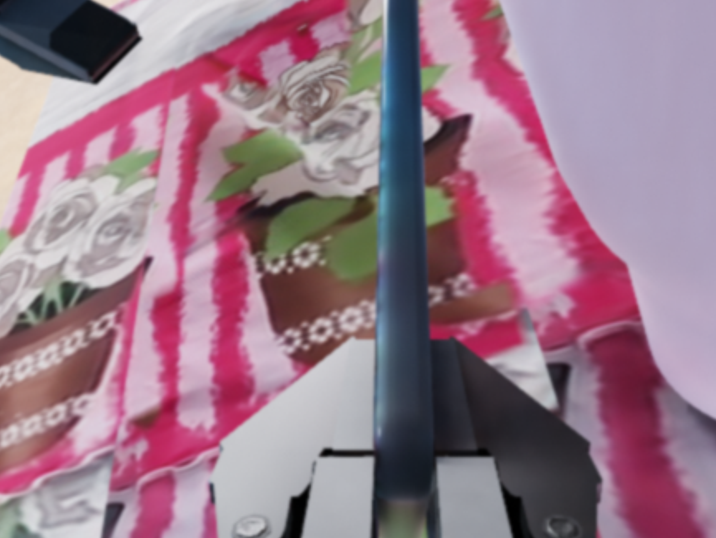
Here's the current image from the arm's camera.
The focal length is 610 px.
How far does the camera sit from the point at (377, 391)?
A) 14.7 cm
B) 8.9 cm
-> B)
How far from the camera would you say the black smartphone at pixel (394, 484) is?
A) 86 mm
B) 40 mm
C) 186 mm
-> A)
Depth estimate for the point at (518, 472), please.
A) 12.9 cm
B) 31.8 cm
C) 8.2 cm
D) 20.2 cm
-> C)
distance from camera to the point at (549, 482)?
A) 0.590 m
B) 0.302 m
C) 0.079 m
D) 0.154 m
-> C)
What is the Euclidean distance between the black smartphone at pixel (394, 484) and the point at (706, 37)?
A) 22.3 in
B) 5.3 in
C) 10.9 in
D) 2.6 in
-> D)
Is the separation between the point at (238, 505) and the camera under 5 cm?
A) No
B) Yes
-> A)
